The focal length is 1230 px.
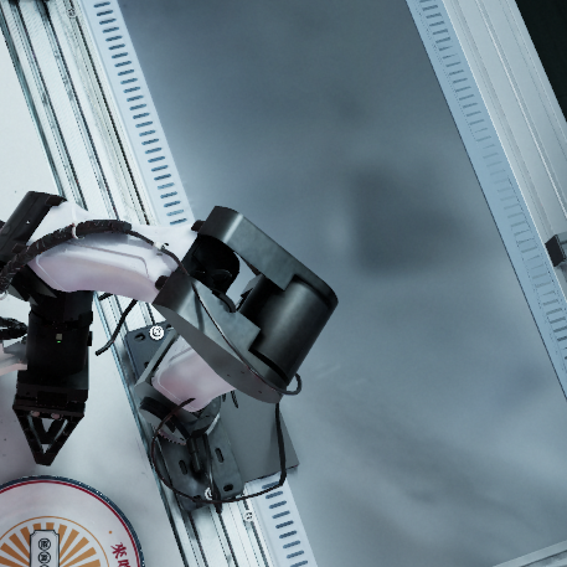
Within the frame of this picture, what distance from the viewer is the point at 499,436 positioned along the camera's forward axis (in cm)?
135.3

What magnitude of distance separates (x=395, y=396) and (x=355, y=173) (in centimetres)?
26.3

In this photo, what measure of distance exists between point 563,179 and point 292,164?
1.062 feet

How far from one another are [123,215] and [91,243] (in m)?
0.39

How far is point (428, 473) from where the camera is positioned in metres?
1.32

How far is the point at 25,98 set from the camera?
1383mm

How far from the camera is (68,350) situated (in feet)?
3.67

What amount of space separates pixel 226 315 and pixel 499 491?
22.21 inches

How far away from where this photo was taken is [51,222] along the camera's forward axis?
3.312 ft

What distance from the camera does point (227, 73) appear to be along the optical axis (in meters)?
1.43

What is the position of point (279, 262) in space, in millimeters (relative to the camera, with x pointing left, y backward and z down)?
(3, -908, -15)

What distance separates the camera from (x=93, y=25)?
1413 millimetres

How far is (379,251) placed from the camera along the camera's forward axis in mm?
1396

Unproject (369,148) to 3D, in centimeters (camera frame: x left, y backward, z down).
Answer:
(-9.8, -143.4, -15.4)

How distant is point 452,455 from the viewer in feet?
4.38

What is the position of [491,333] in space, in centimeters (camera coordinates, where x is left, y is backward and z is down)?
(-23.3, -139.0, 5.6)
